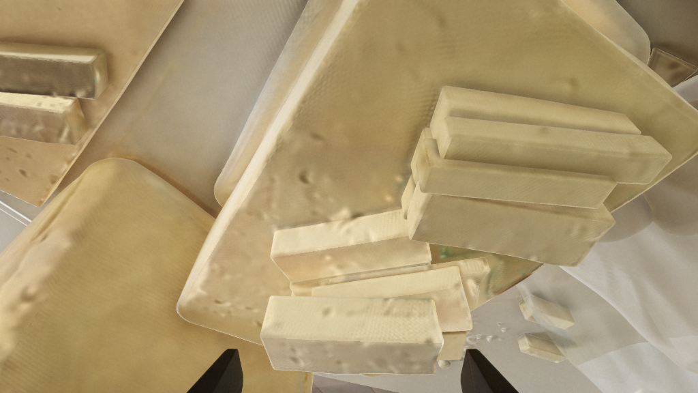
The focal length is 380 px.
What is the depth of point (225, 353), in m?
0.105
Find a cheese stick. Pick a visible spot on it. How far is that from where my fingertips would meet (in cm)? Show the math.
Where the fingertips would meet: pixel (351, 362), depth: about 11.3 cm
Cheese stick: pixel (310, 341), depth: about 10.6 cm
Ahead = object depth - fingertip depth = 10.6 - 11.3 = -0.7 cm
Right of the fingertips: about -1.2 cm
Down from the fingertips: about -0.9 cm
Straight-line distance = sqrt(ahead^2 + right^2 + down^2) = sqrt((-0.7)^2 + (-1.2)^2 + (-0.9)^2) = 1.7 cm
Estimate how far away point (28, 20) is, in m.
0.151
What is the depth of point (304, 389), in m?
0.239
